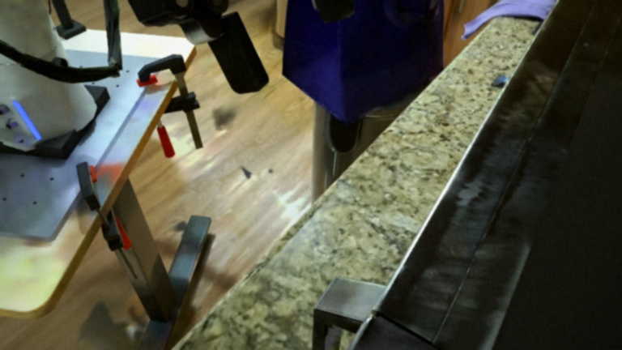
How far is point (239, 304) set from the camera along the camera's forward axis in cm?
51.3

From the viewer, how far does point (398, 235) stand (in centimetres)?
58.0

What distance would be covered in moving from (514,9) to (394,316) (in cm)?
95.2

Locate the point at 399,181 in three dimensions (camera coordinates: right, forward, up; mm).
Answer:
(123, 641, -10)

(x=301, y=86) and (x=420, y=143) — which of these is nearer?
(x=420, y=143)

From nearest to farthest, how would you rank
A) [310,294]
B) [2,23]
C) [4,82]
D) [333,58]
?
1. [310,294]
2. [2,23]
3. [4,82]
4. [333,58]

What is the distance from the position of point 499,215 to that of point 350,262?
0.33 meters

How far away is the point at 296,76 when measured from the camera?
1.12 metres

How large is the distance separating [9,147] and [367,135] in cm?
73.6

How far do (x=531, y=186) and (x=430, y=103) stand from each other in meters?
0.53

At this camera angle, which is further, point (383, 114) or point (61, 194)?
point (383, 114)

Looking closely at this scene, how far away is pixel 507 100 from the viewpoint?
0.987 feet

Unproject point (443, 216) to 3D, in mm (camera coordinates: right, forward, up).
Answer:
(68, 236, -21)

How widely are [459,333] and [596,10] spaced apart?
324mm

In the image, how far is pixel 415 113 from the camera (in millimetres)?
743

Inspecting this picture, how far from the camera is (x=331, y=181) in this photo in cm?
130.4

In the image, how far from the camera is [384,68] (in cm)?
98.1

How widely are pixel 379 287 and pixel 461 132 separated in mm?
523

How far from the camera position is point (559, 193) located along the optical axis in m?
0.25

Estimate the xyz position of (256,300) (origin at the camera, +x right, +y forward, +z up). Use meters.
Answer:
(-0.061, 0.516, -0.140)

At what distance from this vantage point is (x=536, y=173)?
0.837 ft

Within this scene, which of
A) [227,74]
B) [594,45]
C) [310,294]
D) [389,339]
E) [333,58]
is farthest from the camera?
[333,58]

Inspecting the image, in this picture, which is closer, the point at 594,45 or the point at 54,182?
the point at 594,45
